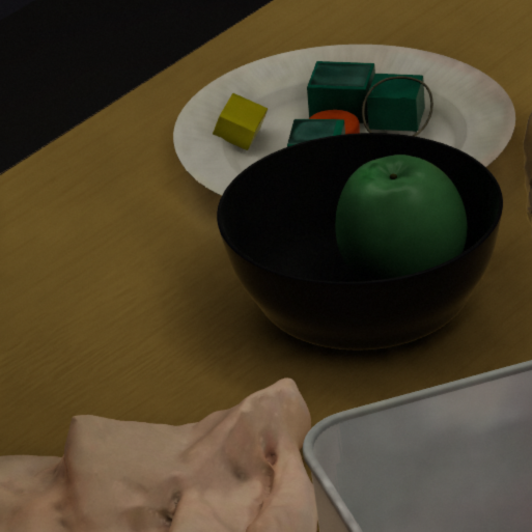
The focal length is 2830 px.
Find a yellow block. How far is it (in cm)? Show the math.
Location: (243, 123)
Opposite edges: (221, 112), (258, 130)
Size in pixels = sqrt((258 - 221)**2 + (130 - 112)**2) = 41 px
Actual size ~ 2.7 cm
Distance from the camera = focal length * actual size / size in pixels = 2830 * 2.7 / 41 = 186.4 cm
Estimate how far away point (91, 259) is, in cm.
177.3
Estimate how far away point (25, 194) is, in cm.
184.5
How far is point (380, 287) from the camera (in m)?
1.615
